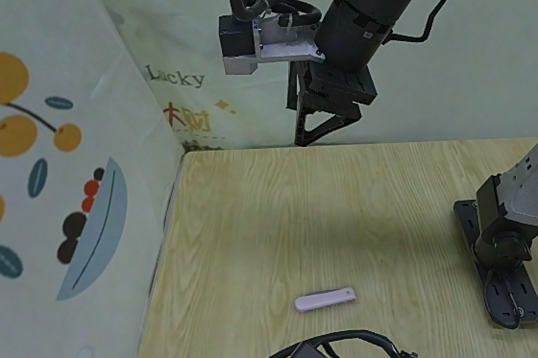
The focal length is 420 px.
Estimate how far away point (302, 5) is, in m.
0.395
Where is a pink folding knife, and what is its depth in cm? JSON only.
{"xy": [339, 294], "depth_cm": 62.9}
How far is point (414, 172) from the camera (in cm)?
77.9
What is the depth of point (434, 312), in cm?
61.4
